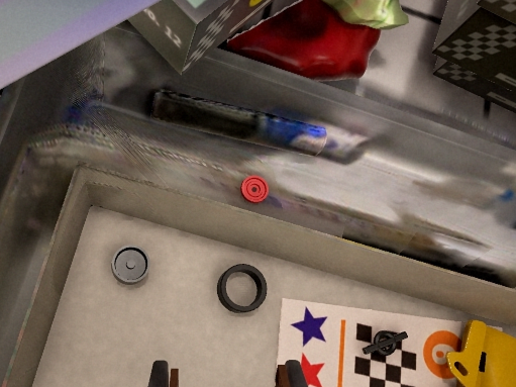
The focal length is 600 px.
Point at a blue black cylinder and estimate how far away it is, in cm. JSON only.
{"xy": [311, 134], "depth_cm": 27.4}
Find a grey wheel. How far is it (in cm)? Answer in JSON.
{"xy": [126, 272], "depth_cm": 25.6}
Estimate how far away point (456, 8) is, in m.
0.266
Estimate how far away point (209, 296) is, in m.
0.265
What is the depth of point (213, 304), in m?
0.264
